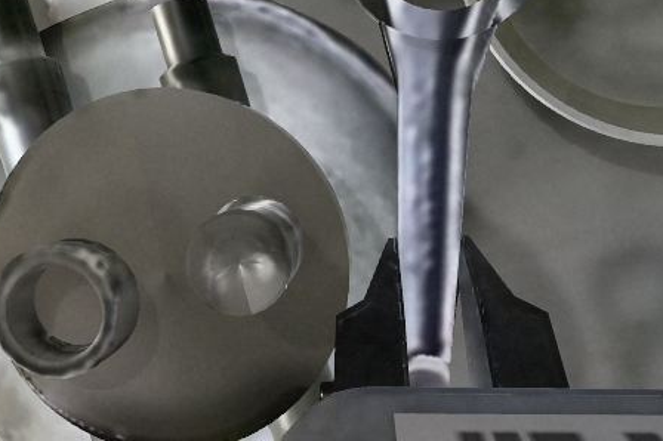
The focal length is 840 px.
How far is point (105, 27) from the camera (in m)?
0.256
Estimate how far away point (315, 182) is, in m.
0.219
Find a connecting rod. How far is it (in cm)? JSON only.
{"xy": [446, 43], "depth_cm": 16.7}
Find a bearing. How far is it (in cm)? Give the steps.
Location: (33, 344)
Edge pixels: (46, 244), (84, 372)
Size in pixels = √((84 - 46)² + (372 - 244)²) = 134 px
Actual size ≈ 3.3 cm
Distance from the camera = focal length × actual size / size in pixels = 840 × 3.3 / 134 = 20.7 cm
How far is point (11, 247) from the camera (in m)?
0.225
